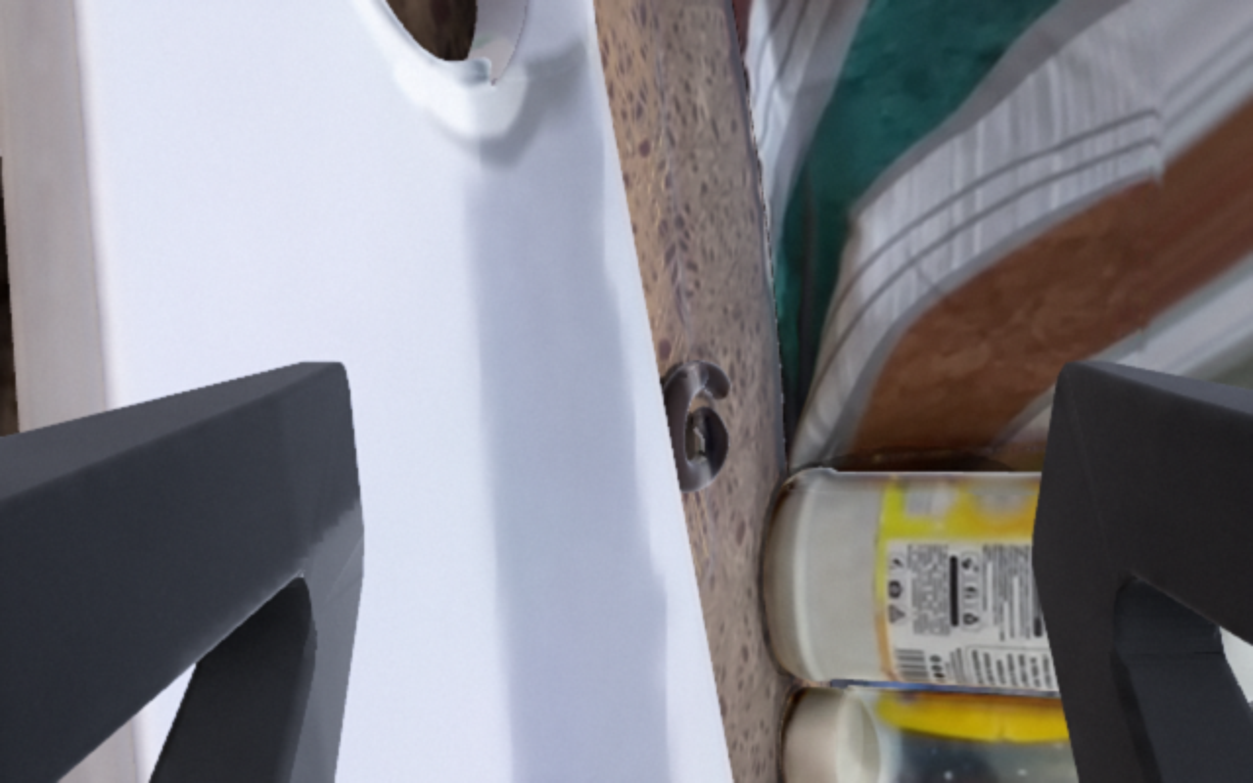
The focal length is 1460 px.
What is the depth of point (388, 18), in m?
0.272
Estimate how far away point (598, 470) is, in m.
0.315
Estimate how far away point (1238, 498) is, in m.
0.062
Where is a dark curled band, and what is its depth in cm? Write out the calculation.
Position in the image: (701, 464)
Edges: (691, 360), (712, 479)
Size in pixels = sqrt((712 - 691)**2 + (479 - 360)**2) = 121 px
Actual size ~ 4.1 cm
Distance from the camera = focal length * actual size / size in pixels = 1460 * 4.1 / 121 = 49.5 cm
